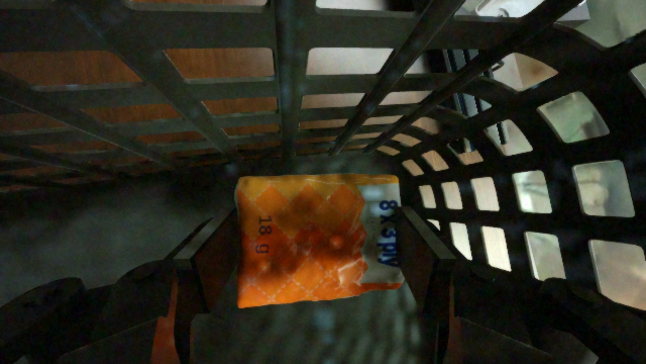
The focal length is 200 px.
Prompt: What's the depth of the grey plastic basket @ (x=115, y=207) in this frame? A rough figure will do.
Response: Roughly 15 centimetres

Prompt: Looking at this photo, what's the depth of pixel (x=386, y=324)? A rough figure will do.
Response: Roughly 18 centimetres

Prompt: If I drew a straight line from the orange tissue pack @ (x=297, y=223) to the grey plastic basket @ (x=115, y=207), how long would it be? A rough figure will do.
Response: Roughly 16 centimetres

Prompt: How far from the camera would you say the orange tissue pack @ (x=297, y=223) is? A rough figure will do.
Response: Roughly 8 centimetres

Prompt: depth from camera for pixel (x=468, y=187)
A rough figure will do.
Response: Roughly 13 centimetres

